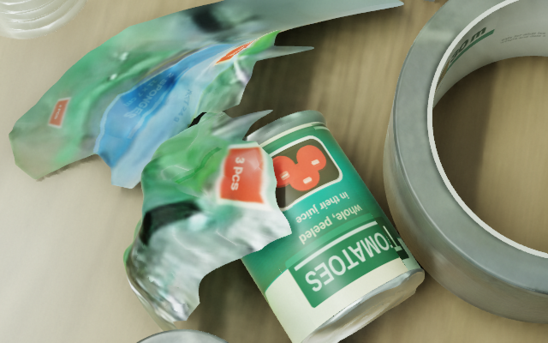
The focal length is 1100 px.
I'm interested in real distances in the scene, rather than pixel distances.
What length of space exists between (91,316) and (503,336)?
5.29 inches

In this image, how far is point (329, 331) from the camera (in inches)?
12.59

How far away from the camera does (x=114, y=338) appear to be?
35.8cm

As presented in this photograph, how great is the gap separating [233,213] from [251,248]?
12 mm

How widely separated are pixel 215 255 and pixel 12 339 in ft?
0.285

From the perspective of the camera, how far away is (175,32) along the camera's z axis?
384 mm

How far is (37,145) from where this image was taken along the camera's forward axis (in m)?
0.376

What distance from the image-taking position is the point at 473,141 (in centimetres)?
37.4

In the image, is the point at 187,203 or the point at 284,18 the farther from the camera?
the point at 284,18

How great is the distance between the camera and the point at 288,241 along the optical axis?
320mm

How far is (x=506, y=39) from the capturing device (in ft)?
1.190

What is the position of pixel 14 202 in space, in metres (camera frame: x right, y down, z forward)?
(-0.088, 0.011, 0.374)

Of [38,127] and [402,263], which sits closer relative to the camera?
[402,263]

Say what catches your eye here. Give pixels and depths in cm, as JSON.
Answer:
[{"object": "grey duct tape roll", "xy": [495, 35], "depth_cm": 35.5}, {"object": "wrapper", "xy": [85, 113], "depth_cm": 37.5}, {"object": "green plastic wrappers", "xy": [187, 213], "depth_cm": 32.2}]

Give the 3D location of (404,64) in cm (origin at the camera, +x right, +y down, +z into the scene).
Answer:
(3.9, -3.2, 32.9)

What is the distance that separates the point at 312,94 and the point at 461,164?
2.23 inches

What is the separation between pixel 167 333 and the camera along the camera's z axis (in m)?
0.292

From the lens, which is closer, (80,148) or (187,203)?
(187,203)
